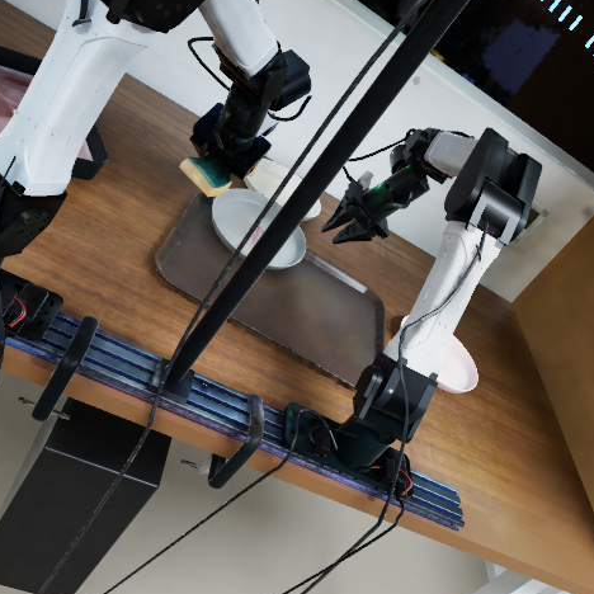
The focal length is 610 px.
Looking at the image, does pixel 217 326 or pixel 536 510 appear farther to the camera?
pixel 536 510

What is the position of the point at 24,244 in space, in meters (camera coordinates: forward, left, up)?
(0.650, 0.273, 0.055)

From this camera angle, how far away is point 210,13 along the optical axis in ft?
2.043

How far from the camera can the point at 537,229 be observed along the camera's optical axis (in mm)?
1464

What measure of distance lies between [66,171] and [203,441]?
0.343m

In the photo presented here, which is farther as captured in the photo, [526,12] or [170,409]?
[526,12]

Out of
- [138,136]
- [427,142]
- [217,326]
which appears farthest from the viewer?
[138,136]

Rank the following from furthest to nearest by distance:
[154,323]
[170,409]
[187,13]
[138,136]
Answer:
1. [138,136]
2. [154,323]
3. [170,409]
4. [187,13]

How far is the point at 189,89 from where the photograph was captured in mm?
1318

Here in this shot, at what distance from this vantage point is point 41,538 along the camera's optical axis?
1139 mm

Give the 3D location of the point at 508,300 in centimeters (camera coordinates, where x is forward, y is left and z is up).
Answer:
(159.7, -56.7, -0.8)

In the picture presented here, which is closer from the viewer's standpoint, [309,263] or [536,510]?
[536,510]

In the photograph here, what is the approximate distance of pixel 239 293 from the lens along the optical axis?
0.654m

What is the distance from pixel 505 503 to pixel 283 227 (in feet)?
2.104

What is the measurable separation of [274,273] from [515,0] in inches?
29.93

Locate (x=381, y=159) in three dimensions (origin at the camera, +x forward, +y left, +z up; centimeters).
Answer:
(138.2, -19.5, 31.8)

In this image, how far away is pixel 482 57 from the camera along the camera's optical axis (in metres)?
1.268

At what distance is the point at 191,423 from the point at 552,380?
90.7 centimetres

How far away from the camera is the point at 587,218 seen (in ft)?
4.721

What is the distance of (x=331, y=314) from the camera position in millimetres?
1074

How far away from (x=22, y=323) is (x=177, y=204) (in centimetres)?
44.0

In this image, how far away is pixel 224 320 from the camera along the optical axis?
2.233 feet

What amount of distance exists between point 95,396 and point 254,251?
0.256 meters
